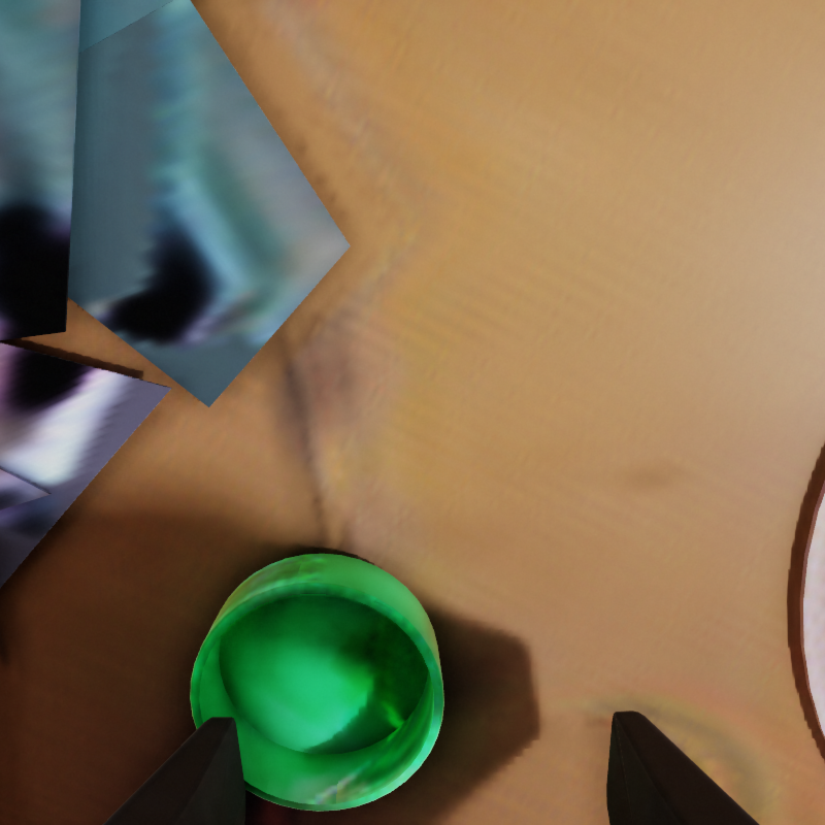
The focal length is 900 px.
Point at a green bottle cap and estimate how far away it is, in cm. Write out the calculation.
Pixel: (350, 675)
Opposite edges: (241, 583), (403, 782)
Size in the image = √((403 - 241)² + (782 - 583)²) = 257 px
Physical size ≈ 3.1 cm
Distance from the camera = focal length · physical size / size in the image = 900 · 3.1 / 257 = 10.9 cm
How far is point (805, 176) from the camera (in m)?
0.102
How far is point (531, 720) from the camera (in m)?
0.119
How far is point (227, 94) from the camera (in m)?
0.099
